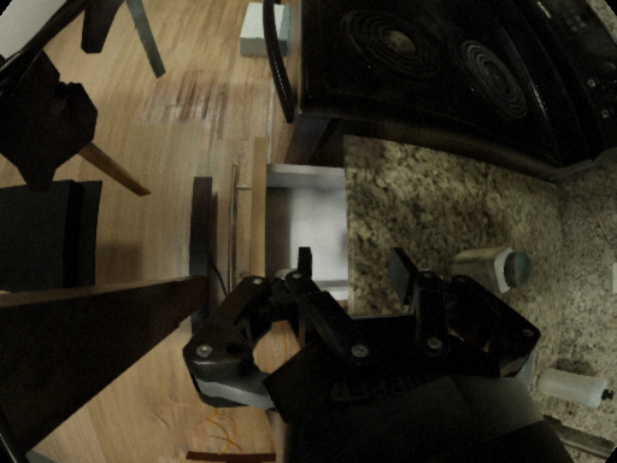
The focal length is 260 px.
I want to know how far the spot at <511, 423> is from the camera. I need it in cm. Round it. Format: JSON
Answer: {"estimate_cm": 3}
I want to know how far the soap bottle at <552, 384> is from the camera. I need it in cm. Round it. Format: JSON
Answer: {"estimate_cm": 32}
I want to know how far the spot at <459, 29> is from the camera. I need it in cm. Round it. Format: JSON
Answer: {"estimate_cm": 37}
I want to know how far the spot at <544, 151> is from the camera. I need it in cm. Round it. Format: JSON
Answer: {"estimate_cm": 37}
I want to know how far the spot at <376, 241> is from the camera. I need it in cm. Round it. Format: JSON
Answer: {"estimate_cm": 32}
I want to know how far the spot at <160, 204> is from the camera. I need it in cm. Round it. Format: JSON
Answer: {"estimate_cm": 105}
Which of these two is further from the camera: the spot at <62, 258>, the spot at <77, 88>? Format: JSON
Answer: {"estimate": "spot at <62, 258>"}
